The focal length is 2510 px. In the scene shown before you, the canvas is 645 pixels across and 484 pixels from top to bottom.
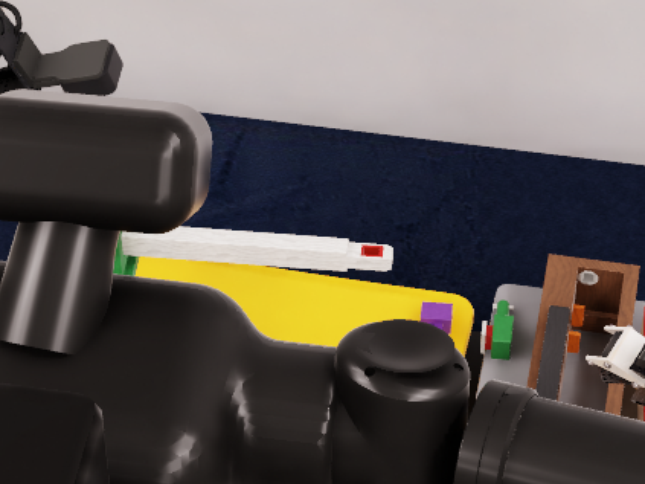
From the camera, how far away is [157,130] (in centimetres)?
154.6

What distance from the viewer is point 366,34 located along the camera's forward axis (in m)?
2.745

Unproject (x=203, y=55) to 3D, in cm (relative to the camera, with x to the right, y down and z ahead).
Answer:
(-13.3, -20.8, 280.3)

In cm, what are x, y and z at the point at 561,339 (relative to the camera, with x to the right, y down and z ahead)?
(22.2, 9.1, 232.8)

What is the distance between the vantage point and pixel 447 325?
7.945 ft

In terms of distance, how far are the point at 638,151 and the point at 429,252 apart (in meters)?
0.307

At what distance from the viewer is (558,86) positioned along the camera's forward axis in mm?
2761

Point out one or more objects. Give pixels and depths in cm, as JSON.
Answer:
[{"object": "stretcher beam", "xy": [308, 258], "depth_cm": 225.5}, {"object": "green block", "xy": [490, 338], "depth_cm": 239.8}]

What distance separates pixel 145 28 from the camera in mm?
2785

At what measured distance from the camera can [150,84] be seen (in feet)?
9.347

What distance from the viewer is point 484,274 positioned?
2644 millimetres

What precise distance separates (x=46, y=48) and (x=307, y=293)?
21.18 inches

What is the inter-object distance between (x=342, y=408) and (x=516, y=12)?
3.917ft

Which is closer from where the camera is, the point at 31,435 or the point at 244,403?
the point at 31,435

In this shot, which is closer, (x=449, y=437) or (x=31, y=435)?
(x=31, y=435)

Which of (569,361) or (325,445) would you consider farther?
(569,361)

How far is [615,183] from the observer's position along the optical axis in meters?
2.732

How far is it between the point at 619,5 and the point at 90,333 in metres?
1.226
